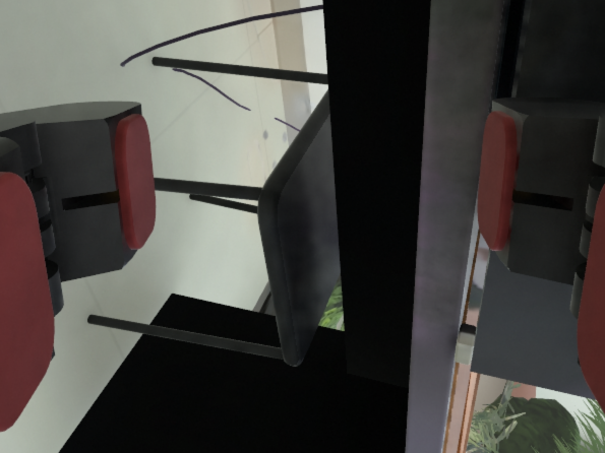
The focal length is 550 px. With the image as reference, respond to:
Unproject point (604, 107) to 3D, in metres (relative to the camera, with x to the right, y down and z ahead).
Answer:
(0.075, -0.030, 0.136)

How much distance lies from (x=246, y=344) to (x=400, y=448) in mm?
357

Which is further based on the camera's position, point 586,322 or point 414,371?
point 414,371

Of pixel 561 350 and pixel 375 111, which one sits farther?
pixel 375 111

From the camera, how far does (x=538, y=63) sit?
0.538 ft

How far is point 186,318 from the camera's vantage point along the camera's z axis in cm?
136.0

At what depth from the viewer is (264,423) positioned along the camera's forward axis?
1.121m

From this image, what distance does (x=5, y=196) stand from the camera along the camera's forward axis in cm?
7.7

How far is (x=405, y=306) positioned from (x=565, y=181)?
0.899m

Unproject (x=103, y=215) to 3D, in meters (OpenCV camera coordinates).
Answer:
(-0.048, -0.003, 0.131)

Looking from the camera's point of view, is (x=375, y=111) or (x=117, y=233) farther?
(x=375, y=111)

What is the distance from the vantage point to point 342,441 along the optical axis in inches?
42.37

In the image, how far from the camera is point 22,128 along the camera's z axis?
0.341 ft

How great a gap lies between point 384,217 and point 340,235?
0.094m

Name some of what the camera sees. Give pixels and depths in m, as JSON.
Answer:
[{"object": "black chair", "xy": [309, 232], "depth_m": 0.931}]

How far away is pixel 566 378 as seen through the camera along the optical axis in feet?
0.712

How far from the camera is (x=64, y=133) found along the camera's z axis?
122mm

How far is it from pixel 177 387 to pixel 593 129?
47.34 inches
